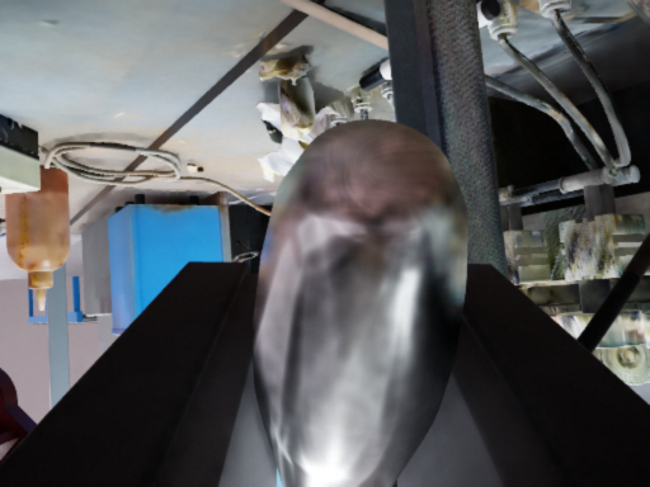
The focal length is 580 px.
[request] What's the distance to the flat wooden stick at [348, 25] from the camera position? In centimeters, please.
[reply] 38.8 cm
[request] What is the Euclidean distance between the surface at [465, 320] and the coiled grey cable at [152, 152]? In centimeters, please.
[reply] 65.4 cm
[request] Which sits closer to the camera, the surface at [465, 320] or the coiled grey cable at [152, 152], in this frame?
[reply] The surface at [465, 320]
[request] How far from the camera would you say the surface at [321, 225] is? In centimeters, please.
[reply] 2.2 cm
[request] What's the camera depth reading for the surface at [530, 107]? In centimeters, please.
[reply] 60.5 cm
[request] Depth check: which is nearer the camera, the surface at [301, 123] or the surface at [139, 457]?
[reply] The surface at [139, 457]
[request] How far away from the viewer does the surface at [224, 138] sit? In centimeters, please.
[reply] 64.8 cm
